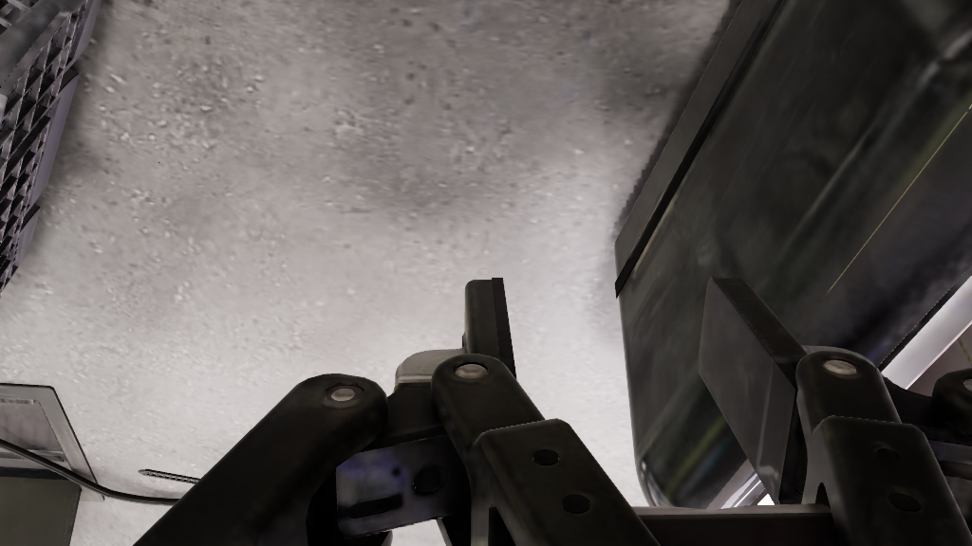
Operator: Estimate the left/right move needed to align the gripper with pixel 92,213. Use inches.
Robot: left: 9.2
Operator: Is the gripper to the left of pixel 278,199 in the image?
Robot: No
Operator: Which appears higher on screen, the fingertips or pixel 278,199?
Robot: Pixel 278,199
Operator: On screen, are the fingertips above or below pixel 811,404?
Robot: Above
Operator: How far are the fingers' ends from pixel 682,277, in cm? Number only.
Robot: 17.4
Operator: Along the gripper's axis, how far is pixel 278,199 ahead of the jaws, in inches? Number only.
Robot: 11.2
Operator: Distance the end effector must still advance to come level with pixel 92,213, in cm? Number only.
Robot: 29.7
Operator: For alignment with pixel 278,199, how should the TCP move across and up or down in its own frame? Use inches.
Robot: left: 5.0 and down: 2.3
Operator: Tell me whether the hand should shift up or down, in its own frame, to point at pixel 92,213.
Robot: down
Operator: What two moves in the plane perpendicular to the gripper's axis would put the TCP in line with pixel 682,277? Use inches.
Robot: right: 2.4 and down: 2.1
